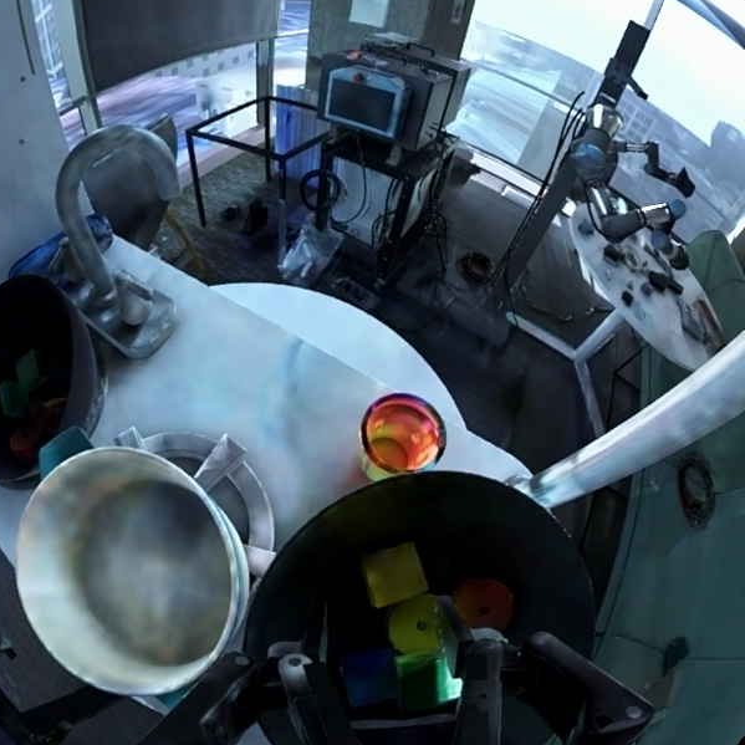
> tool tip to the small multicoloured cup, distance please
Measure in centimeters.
13.5 cm.
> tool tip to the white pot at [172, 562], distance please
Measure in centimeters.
12.4 cm.
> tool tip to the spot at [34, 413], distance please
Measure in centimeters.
31.4 cm.
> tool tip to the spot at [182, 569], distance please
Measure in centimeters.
11.8 cm.
